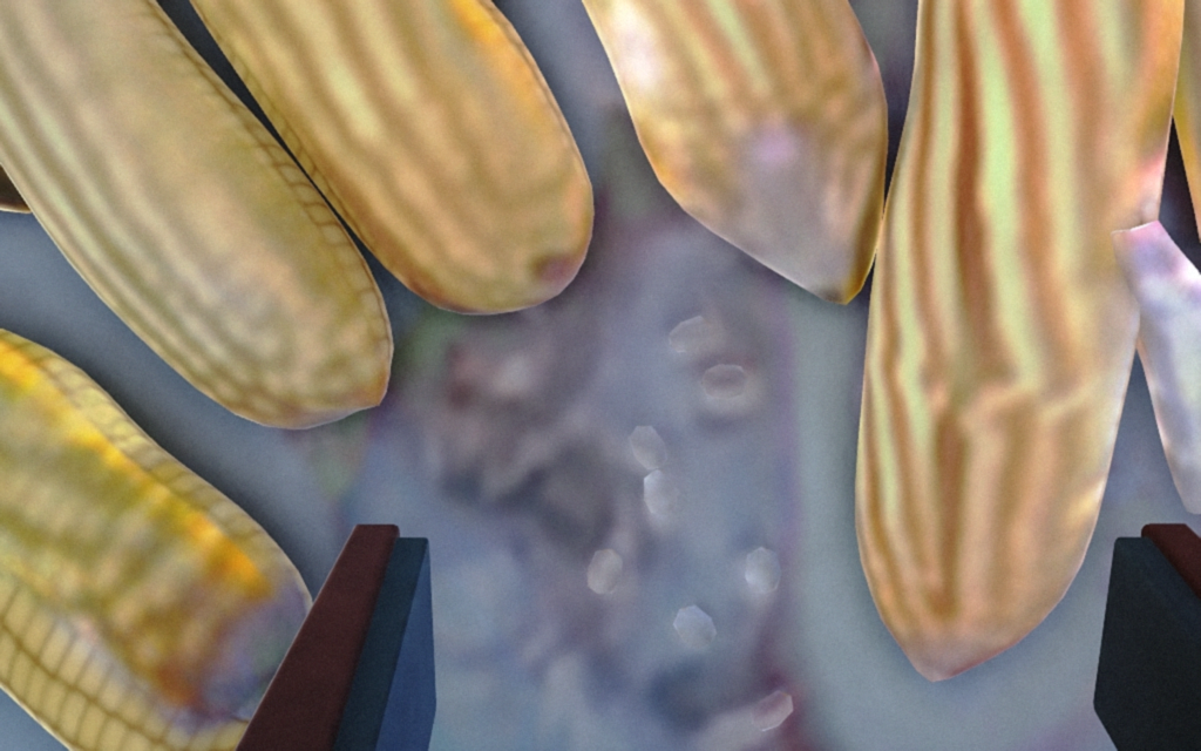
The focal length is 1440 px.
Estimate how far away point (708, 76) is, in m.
0.256
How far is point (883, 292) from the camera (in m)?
0.269
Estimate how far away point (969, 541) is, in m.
0.252
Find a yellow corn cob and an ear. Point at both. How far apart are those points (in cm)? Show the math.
Yellow corn cob: pixel (387, 93), depth ≈ 25.8 cm
Ear: pixel (191, 220), depth ≈ 25.5 cm
Offset in the image plane ≈ 4.1 cm
Depth offset = 25.8 - 25.5 = 0.3 cm
Straight-line distance = √(offset in the image plane² + depth offset²) = √(4.1² + 0.3²) = 4.1 cm
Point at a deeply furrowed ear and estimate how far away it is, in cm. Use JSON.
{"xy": [1018, 170], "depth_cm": 24.7}
